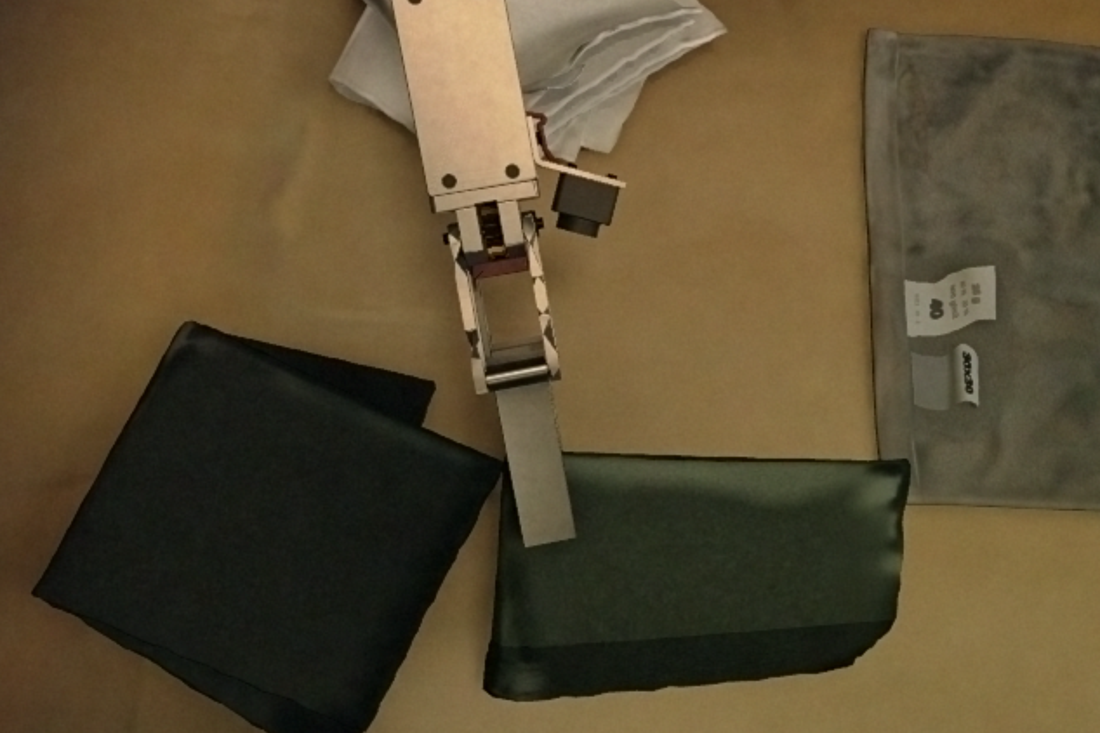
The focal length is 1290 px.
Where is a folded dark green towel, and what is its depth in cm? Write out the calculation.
Position in the image: (692, 554)
Edges: (495, 575), (901, 584)
Size in the image = √((901 - 495)² + (584 - 575)²) = 406 px
True size ≈ 16.9 cm
Distance = focal length · true size / size in the image = 1290 · 16.9 / 406 = 53.7 cm
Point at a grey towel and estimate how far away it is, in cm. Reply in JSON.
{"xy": [1062, 224], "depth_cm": 77.9}
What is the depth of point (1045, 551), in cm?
71.8
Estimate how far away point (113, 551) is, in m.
0.617
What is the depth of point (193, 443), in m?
0.637
